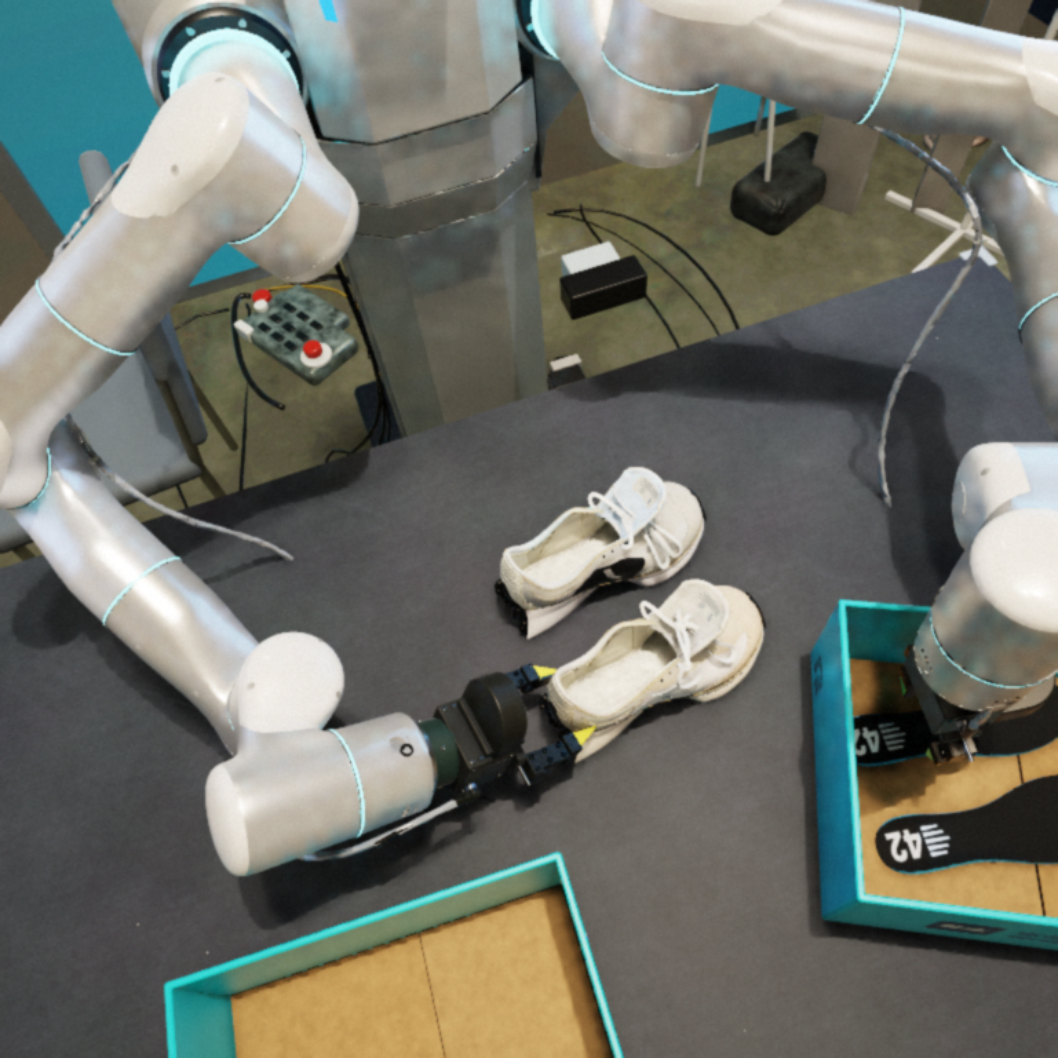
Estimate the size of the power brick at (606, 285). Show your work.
Actual span ≈ 25.3 cm
Endpoints: (562, 300), (646, 273)
Apparent span = √((646 - 562)² + (300 - 273)²) = 88 px
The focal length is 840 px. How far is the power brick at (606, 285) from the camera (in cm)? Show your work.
Depth = focal length · actual span / apparent span = 840 · 25.3 / 88 = 241.5 cm
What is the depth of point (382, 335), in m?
1.339
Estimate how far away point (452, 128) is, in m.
1.020
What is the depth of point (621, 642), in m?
0.967
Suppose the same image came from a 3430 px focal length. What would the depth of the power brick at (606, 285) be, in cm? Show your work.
Depth = focal length · actual span / apparent span = 3430 · 25.3 / 88 = 986.1 cm
